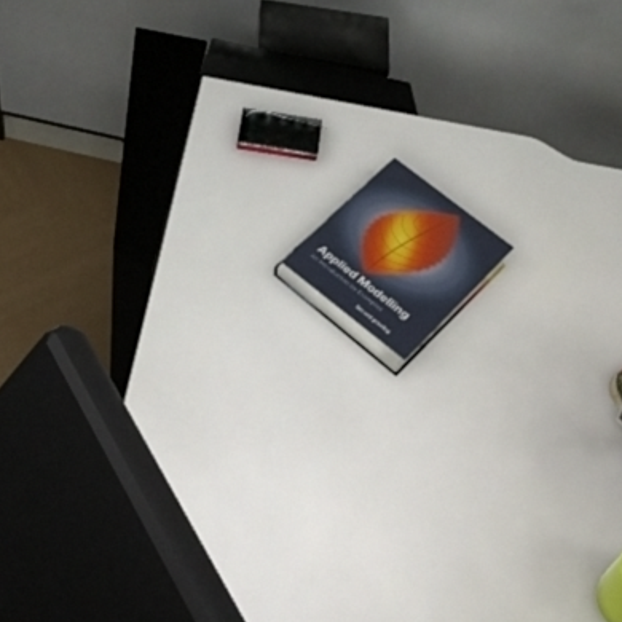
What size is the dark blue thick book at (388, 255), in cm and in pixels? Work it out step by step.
Physical size ≈ 20.7 cm
Opposite edges: (339, 206), (452, 319)
Size in the image = √((452 − 339)² + (319 − 206)²) = 160 px
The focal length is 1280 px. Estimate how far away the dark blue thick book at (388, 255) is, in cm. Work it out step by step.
Distance = focal length × physical size / size in the image = 1280 × 20.7 / 160 = 165.6 cm
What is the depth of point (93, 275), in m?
2.530
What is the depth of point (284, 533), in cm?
149.3
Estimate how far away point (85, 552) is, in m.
0.712
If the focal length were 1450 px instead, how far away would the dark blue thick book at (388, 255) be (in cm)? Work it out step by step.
Distance = focal length × physical size / size in the image = 1450 × 20.7 / 160 = 187.6 cm
